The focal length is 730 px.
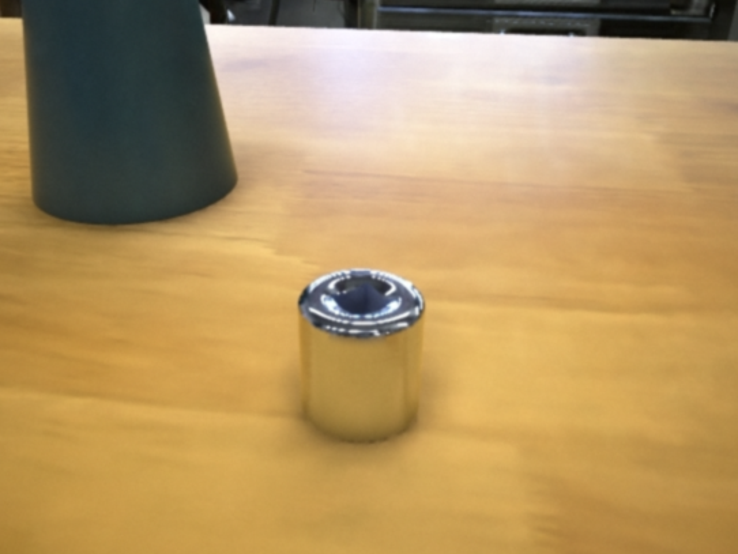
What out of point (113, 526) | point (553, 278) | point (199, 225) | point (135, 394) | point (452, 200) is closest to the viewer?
point (113, 526)

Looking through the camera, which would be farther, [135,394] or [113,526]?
[135,394]

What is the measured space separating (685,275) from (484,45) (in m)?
0.33

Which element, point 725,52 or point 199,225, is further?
point 725,52

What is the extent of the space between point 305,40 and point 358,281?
1.334ft

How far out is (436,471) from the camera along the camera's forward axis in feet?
0.50

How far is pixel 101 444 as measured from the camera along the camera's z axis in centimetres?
15.6

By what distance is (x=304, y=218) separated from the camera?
25.8 cm

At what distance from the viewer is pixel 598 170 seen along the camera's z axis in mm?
303

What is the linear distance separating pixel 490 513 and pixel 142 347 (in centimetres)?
9.7

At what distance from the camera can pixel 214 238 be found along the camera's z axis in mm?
243

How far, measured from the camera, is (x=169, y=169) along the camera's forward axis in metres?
0.25

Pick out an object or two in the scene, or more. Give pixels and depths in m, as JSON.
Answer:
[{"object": "shiny metal cylinder", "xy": [351, 380], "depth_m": 0.150}]

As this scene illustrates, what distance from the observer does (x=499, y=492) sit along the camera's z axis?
0.15m

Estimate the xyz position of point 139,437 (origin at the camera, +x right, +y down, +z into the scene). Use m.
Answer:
(-0.050, 0.035, 0.158)

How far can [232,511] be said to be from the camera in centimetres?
14.1

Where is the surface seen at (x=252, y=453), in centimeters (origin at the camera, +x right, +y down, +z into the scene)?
(-2.5, 3.7, 15.5)

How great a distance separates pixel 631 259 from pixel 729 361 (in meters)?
0.06
